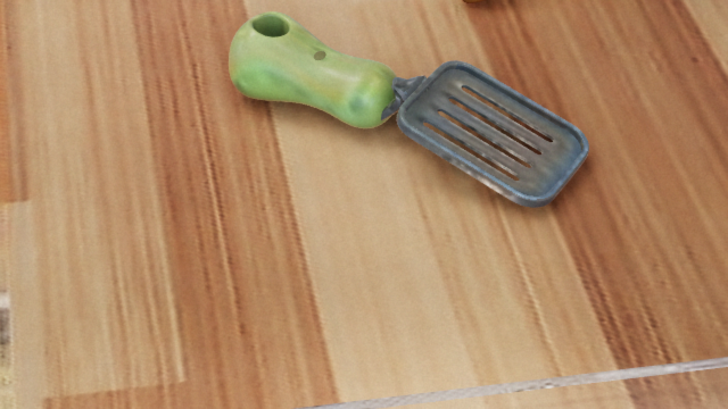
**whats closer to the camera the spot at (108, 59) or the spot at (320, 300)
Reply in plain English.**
That's the spot at (320, 300).

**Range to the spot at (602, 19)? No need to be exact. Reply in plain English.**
Estimated at 53 cm.

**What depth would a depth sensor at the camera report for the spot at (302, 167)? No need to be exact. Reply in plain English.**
Looks like 47 cm.

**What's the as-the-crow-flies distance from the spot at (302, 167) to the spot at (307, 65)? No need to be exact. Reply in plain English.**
Estimated: 3 cm.

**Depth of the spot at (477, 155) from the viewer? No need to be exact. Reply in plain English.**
Around 48 cm.

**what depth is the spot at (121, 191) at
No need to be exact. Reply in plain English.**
About 46 cm from the camera.

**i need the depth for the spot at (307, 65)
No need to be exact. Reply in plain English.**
About 48 cm.

